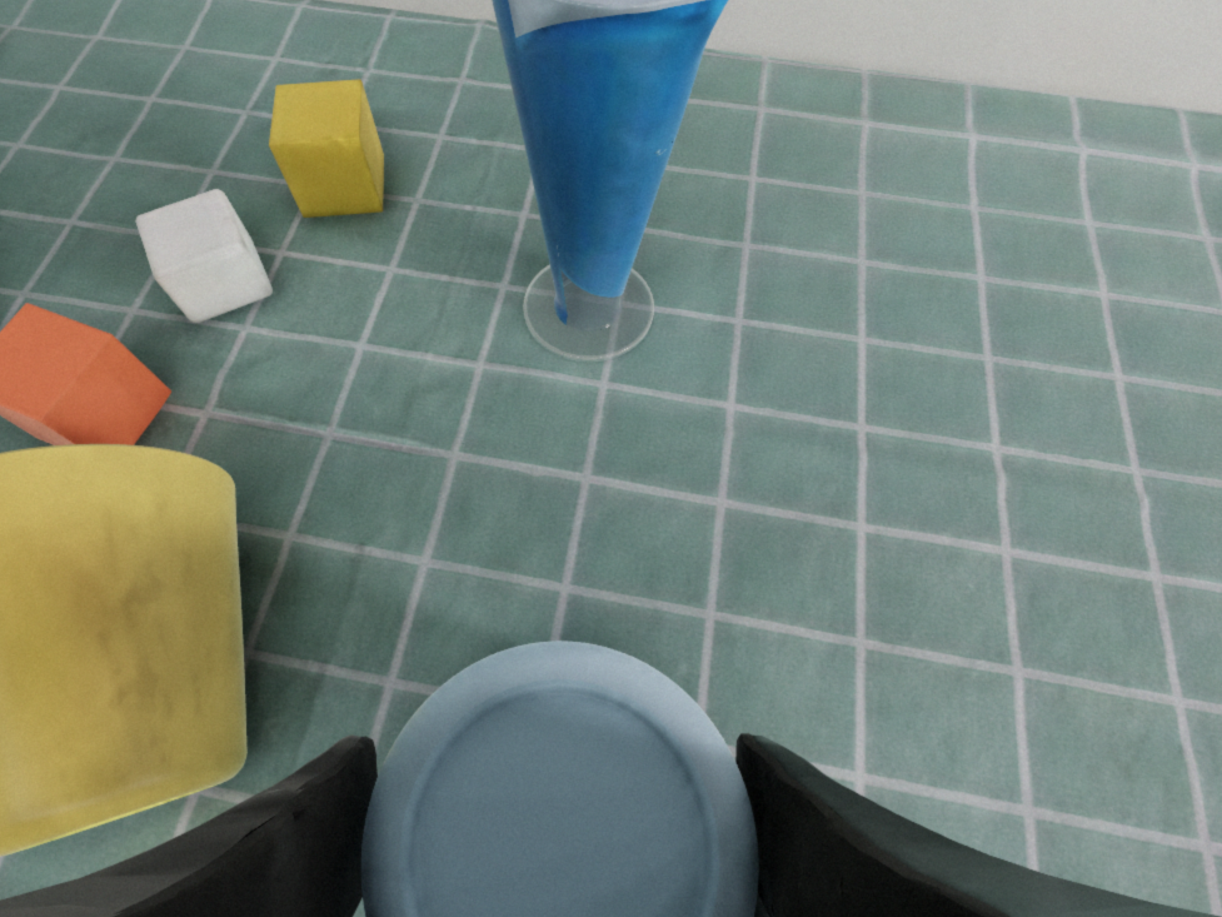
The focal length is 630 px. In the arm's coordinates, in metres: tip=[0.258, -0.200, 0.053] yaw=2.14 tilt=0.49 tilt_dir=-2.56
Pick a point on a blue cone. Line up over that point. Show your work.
Blue cone: at (579, 18)
Where the gripper would land: (562, 776)
Error right in the picture ≈ 0.004 m
Error up in the picture ≈ 0.144 m
Picture right, in the arm's axes = (cos(yaw), sin(yaw)) = (cos(2.14), sin(2.14)) = (-0.539, 0.842)
Picture up, in the arm's axes = (-sin(yaw), cos(yaw)) = (-0.842, -0.539)
Move = error right * picture right + error up * picture up = 0.004 * (-0.539, 0.842) + 0.144 * (-0.842, -0.539) = (-0.123, -0.074) m
New position = tip + move = (0.258, -0.200) + (-0.123, -0.074) = (0.135, -0.274) m
Distance to move = sqrt((-0.123)^2 + (-0.074)^2) = 0.144 m
Lined up before the move (within 0.02 m)? 0.144 >= 0.02, so no
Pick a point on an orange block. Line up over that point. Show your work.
Orange block: at (35, 365)
Where the gripper would land: (562, 776)
Error right in the picture ≈ -0.165 m
Error up in the picture ≈ 0.120 m
Picture right, in the arm's axes = (cos(yaw), sin(yaw)) = (cos(2.14), sin(2.14)) = (-0.539, 0.842)
Picture up, in the arm's axes = (-sin(yaw), cos(yaw)) = (-0.842, -0.539)
Move = error right * picture right + error up * picture up = -0.165 * (-0.539, 0.842) + 0.120 * (-0.842, -0.539) = (-0.012, -0.204) m
New position = tip + move = (0.258, -0.200) + (-0.012, -0.204) = (0.246, -0.404) m
Distance to move = sqrt((-0.012)^2 + (-0.204)^2) = 0.204 m
Lined up before the move (within 0.02 m)? 0.204 >= 0.02, so no
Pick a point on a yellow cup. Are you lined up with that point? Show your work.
Yellow cup: at (128, 644)
Where the gripper would land: (562, 776)
Error right in the picture ≈ -0.098 m
Error up in the picture ≈ 0.028 m
Picture right, in the arm's axes = (cos(yaw), sin(yaw)) = (cos(2.14), sin(2.14)) = (-0.539, 0.842)
Picture up, in the arm's axes = (-sin(yaw), cos(yaw)) = (-0.842, -0.539)
Move = error right * picture right + error up * picture up = -0.098 * (-0.539, 0.842) + 0.028 * (-0.842, -0.539) = (0.029, -0.098) m
New position = tip + move = (0.258, -0.200) + (0.029, -0.098) = (0.287, -0.298) m
Distance to move = sqrt(0.029^2 + (-0.098)^2) = 0.102 m
Lined up (within 0.02 m)? 0.102 >= 0.02, so no
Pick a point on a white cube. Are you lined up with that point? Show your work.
White cube: at (210, 268)
Where the gripper would land: (562, 776)
Error right in the picture ≈ -0.127 m
Error up in the picture ≈ 0.170 m
Picture right, in the arm's axes = (cos(yaw), sin(yaw)) = (cos(2.14), sin(2.14)) = (-0.539, 0.842)
Picture up, in the arm's axes = (-sin(yaw), cos(yaw)) = (-0.842, -0.539)
Move = error right * picture right + error up * picture up = -0.127 * (-0.539, 0.842) + 0.170 * (-0.842, -0.539) = (-0.075, -0.199) m
New position = tip + move = (0.258, -0.200) + (-0.075, -0.199) = (0.183, -0.399) m
Distance to move = sqrt((-0.075)^2 + (-0.199)^2) = 0.213 m
Lined up (within 0.02 m)? 0.213 >= 0.02, so no
